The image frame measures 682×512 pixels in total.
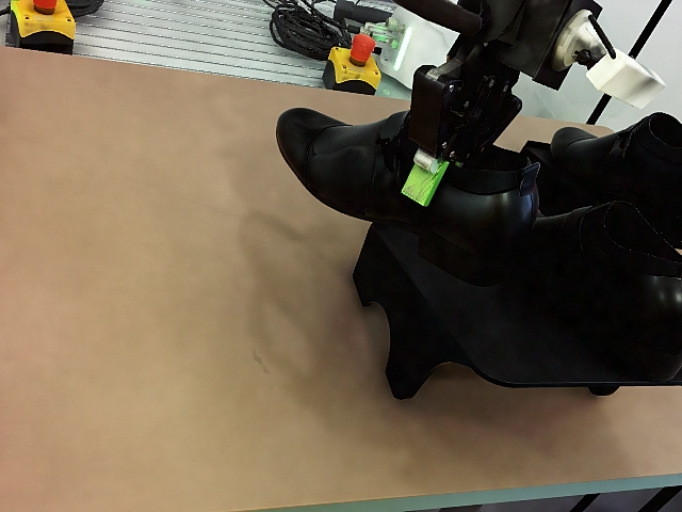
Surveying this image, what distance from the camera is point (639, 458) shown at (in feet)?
2.38

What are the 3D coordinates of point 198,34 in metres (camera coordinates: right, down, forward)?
(-0.240, -0.373, 1.322)

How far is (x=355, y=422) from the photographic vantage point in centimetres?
65.3

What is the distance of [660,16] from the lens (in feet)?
4.38

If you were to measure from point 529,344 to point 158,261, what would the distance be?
33.8cm

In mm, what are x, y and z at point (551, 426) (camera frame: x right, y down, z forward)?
(193, 156, 719)

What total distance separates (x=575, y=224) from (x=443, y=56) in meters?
0.72

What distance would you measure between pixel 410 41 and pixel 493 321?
2.606 ft

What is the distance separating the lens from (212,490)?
569mm

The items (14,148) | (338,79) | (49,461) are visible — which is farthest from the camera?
(338,79)

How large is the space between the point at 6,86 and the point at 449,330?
0.55m

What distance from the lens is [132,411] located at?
597 mm

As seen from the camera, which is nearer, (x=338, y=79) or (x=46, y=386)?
(x=46, y=386)

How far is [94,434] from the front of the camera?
57.2 cm

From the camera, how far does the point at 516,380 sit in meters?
0.57

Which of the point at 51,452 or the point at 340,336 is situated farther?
the point at 340,336

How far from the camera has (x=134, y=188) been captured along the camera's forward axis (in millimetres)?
783
